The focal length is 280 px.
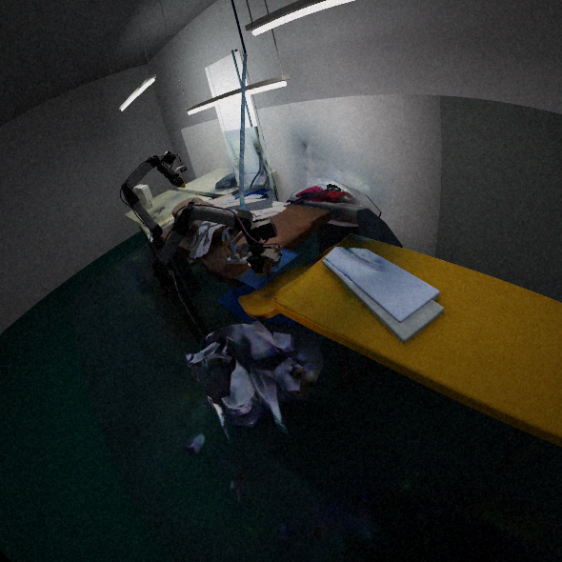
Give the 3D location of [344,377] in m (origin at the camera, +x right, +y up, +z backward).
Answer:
(0.326, -0.504, -1.348)

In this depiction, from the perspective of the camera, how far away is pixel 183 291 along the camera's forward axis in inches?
71.22

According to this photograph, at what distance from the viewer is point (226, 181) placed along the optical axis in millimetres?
2787

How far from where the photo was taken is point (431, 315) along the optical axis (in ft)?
2.383

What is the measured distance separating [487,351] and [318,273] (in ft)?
2.129

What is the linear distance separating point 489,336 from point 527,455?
672mm

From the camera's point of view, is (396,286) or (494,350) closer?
(494,350)

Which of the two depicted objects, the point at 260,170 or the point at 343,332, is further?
the point at 260,170

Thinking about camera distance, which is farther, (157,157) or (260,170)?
(260,170)

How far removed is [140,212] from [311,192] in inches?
45.92

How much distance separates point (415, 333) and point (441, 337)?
0.079 meters

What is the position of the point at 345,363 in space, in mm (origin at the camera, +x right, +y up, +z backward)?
(310, -402, -1276)

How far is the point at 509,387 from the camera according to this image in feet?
1.623

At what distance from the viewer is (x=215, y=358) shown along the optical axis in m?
1.201

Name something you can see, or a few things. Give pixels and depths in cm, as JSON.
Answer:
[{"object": "blue tray", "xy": [286, 263], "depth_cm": 122.0}, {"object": "pale rectangular slab", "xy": [403, 332], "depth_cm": 71.0}]

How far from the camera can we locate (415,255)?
985 mm

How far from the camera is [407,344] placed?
69.9 centimetres

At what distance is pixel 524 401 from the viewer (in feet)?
1.469
